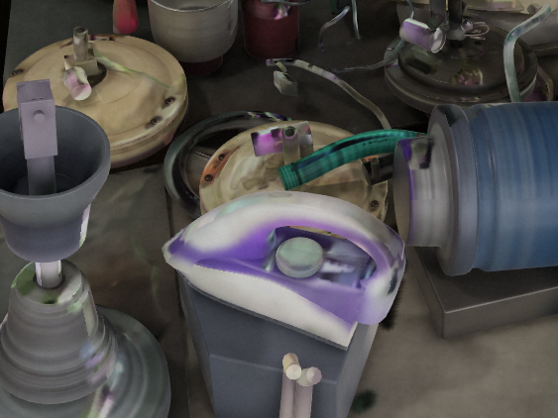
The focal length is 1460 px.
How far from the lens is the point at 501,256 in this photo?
4.337 ft

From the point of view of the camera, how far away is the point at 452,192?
4.279 ft

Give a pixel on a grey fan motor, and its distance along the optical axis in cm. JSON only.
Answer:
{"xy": [58, 364], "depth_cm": 121.9}

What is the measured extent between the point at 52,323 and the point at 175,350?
21.2 cm

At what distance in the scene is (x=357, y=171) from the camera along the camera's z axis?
57.74 inches

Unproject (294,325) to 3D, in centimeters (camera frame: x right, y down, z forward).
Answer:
(1.4, 10.1, 128.5)

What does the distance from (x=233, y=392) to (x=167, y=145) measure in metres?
0.39

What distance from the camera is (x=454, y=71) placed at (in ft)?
5.10

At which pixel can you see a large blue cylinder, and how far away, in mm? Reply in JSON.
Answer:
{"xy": [501, 223], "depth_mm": 1297}

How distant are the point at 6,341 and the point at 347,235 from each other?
29.5 centimetres

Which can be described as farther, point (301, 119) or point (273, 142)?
point (301, 119)

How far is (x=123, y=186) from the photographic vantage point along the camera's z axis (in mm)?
1539

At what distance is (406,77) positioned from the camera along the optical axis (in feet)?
5.16

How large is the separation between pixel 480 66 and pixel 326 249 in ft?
1.22

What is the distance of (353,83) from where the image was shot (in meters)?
1.67

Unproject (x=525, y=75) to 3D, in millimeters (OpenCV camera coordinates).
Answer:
(267, -144, 1572)

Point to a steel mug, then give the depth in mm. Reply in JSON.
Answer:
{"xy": [189, 25], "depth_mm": 1608}

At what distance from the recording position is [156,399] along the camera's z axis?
128.7 centimetres

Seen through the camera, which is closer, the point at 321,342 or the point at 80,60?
the point at 321,342

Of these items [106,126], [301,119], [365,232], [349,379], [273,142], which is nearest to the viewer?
[365,232]
